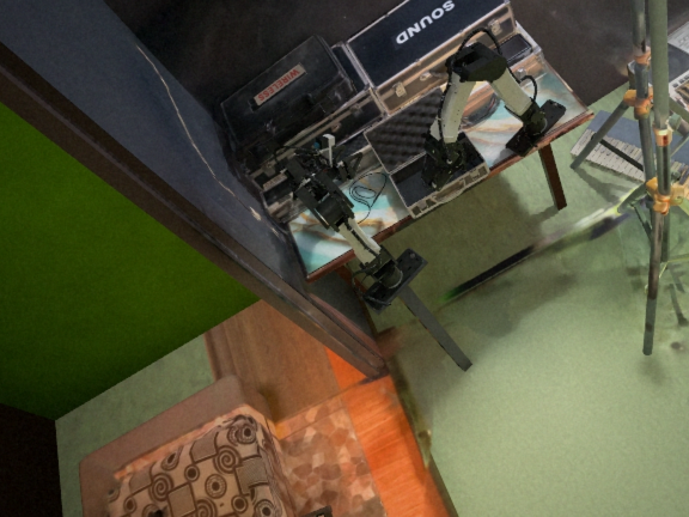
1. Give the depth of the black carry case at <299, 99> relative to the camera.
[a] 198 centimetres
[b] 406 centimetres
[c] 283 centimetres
a
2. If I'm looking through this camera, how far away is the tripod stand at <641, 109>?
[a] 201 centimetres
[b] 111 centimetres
a
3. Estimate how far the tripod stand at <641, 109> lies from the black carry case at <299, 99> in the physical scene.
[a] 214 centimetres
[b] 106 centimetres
b
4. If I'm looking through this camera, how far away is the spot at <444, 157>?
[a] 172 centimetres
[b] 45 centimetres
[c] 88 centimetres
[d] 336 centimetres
a
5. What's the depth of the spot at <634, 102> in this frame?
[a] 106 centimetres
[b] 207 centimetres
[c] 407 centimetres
b
